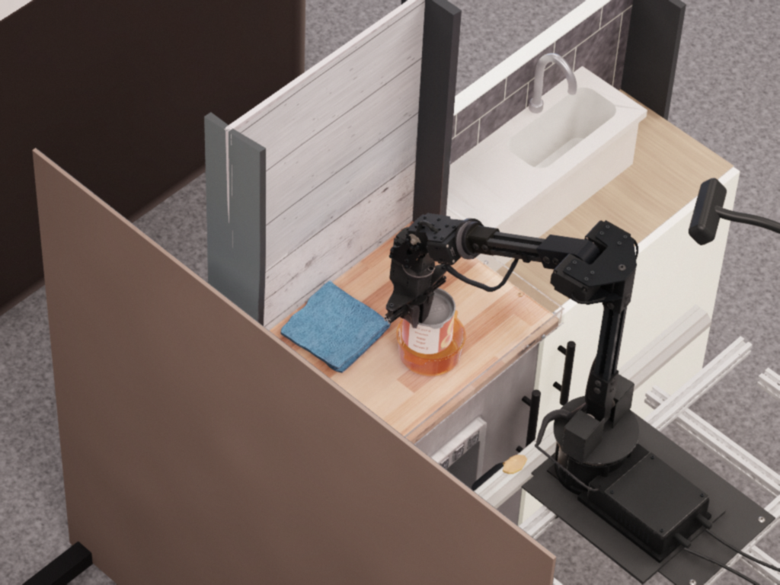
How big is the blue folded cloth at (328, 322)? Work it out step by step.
Physical size: about 10.3 cm
Edge pixels: (304, 306), (367, 349)
Size in pixels = sqrt((367 - 304)^2 + (349 - 306)^2) = 76 px
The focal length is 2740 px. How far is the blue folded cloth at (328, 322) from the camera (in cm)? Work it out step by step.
Distance from the camera = focal length * physical size / size in pixels = 2740 * 10.3 / 76 = 371.3 cm
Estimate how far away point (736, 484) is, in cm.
411.8
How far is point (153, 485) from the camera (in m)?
3.667
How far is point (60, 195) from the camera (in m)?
3.379
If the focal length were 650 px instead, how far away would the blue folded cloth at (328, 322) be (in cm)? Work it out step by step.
Distance from the camera = focal length * physical size / size in pixels = 650 * 10.3 / 76 = 88.1 cm
